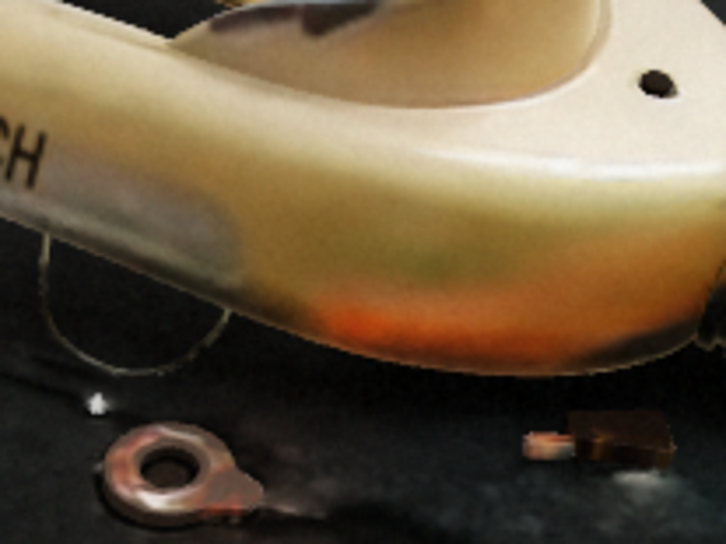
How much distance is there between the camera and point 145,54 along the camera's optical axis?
0.249 m

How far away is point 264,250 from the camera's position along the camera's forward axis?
252 millimetres

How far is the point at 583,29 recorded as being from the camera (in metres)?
0.263

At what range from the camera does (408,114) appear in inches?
9.63

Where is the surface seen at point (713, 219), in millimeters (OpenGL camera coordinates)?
(53, 8, -250)

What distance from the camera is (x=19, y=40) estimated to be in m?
0.252

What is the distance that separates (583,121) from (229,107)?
52 mm

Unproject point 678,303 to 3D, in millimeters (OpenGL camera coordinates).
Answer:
(49, -5, -258)

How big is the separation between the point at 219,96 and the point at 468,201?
0.038 metres

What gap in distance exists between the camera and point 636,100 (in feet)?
0.847

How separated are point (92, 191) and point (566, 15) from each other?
7.5 cm

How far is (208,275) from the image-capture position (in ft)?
0.854

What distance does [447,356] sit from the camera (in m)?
0.260

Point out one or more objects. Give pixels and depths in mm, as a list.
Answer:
- fork assembly [387,156]: 240 mm
- copper washer [163,507]: 251 mm
